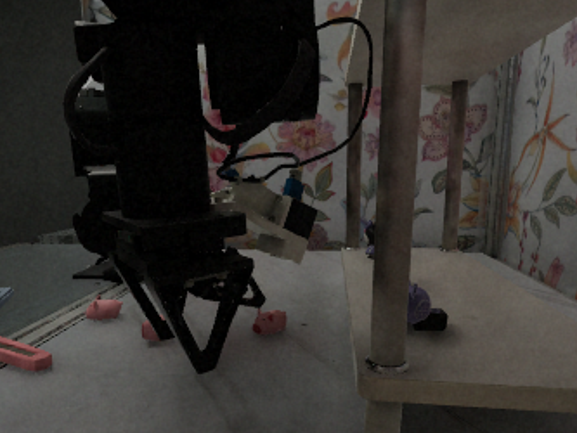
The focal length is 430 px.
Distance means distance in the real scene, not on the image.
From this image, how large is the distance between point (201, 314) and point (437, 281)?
0.316 meters

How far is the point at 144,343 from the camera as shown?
486mm

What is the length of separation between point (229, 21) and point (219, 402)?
0.954 feet

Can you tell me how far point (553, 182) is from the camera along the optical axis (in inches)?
33.77

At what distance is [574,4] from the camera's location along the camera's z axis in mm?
394

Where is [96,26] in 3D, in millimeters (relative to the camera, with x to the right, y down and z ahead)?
(-110, -104, 253)

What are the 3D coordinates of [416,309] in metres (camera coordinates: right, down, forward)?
(0.100, 0.077, 0.342)

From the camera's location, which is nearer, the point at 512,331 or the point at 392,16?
the point at 392,16

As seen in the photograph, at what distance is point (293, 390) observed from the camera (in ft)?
1.243

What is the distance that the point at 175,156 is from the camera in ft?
0.828

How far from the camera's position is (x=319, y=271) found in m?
0.862

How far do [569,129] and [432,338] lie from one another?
2.185ft

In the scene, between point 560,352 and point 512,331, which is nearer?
point 560,352

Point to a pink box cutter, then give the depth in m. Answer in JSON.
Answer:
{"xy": [4, 350], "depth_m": 0.428}

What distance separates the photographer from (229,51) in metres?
0.247

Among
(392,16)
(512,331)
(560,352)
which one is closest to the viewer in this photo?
(392,16)

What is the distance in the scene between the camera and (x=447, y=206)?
0.717 m

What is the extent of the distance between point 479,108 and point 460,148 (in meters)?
0.443
